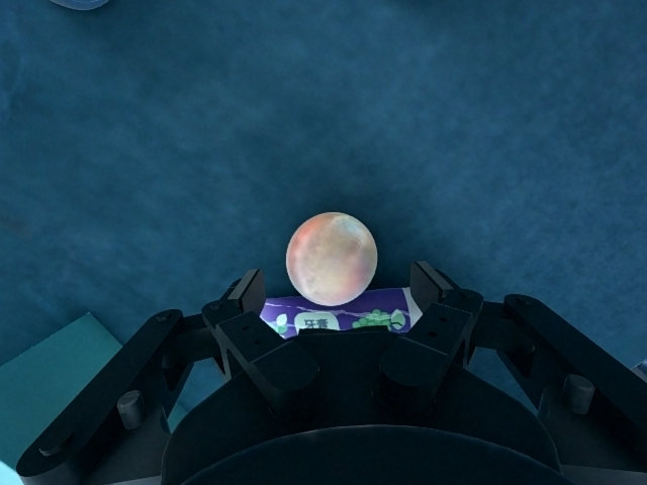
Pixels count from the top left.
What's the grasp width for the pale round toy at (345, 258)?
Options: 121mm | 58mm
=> 58mm
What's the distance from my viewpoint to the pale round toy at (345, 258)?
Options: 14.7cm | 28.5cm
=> 14.7cm
